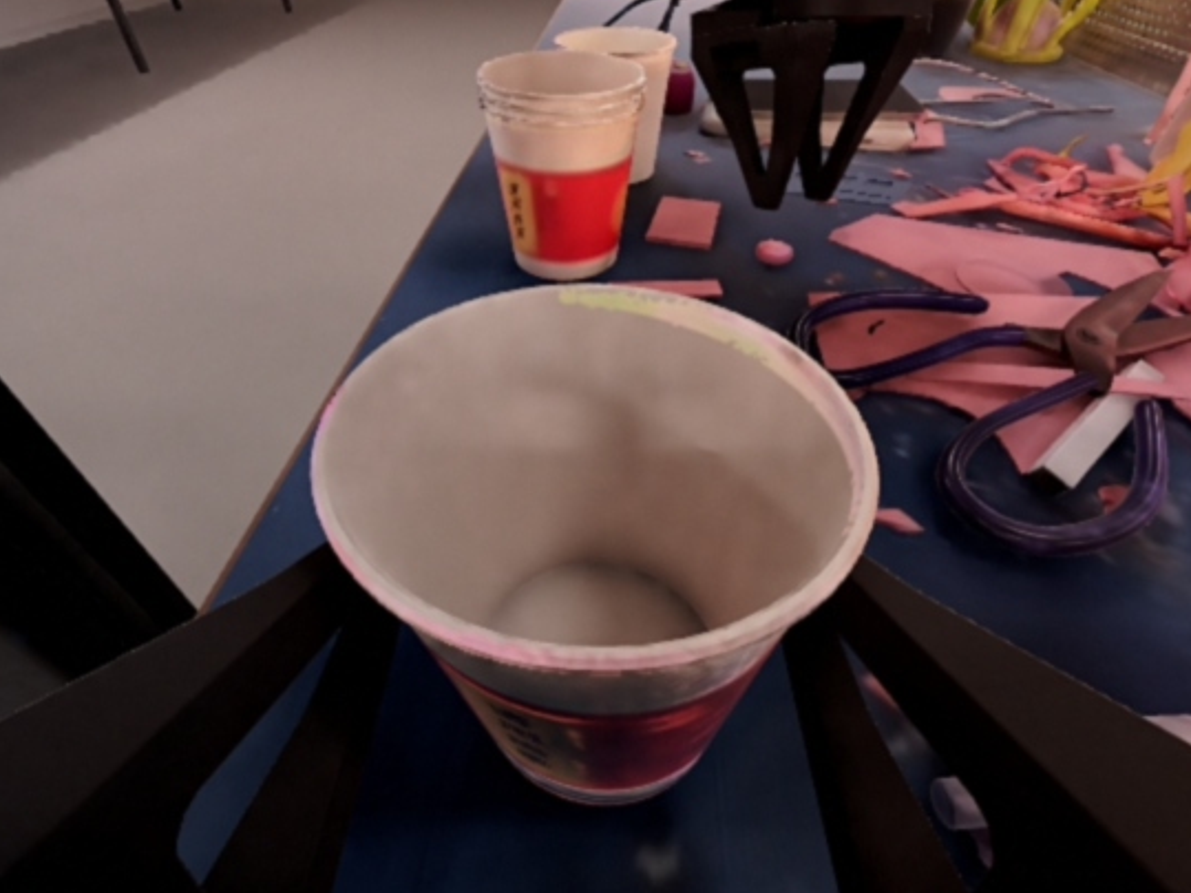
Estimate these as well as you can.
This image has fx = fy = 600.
From the camera, how far is the yellow green openwork holder at (x=1039, y=16)? Measure in cm. A rough figure will do.
62 centimetres.
What's the minimum gripper opening that fits around the paper cup at (x=533, y=429)? Measure in cm. A rough figure will do.
8 centimetres.
How long would a straight line from the paper cup at (x=533, y=429) to the angular pink sheet at (x=937, y=242) be? Measure in cm. A rough figure will do.
29 centimetres.
What's the range from the camera to the paper cup at (x=533, y=429)? Measure in cm. A rough figure will do.
13 centimetres.
